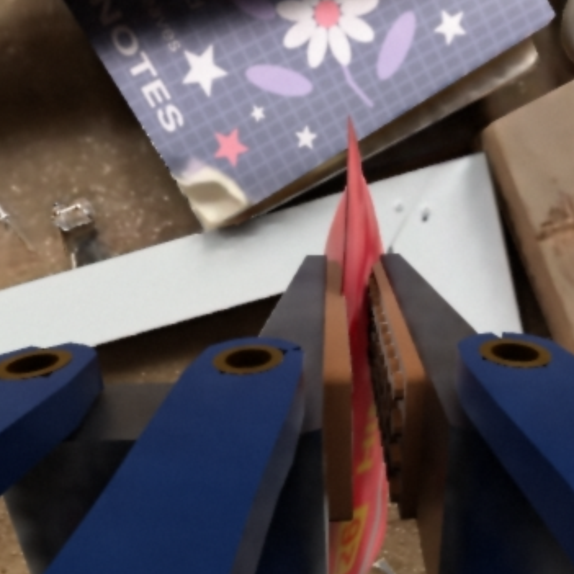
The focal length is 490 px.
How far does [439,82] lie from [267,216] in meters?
0.114

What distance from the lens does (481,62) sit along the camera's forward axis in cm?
25.4

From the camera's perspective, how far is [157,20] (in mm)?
277

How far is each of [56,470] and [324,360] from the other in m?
0.027

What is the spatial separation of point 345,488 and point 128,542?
0.036m

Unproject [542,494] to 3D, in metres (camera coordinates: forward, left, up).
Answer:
(0.026, -0.015, -0.012)

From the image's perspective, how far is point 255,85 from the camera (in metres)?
0.272

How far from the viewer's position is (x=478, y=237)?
0.274 m

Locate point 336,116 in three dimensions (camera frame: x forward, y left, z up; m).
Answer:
(0.266, -0.028, 0.087)

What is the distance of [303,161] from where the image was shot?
0.268 m

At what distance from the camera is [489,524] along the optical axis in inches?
1.53

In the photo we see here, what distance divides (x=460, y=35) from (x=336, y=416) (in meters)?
0.257

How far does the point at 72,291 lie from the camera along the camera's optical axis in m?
0.300

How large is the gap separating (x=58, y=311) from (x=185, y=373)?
0.953 ft

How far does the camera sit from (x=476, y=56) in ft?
0.818

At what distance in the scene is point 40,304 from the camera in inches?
11.93

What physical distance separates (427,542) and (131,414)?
0.107 ft

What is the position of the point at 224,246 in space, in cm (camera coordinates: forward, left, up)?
(28.9, 3.3, 2.1)
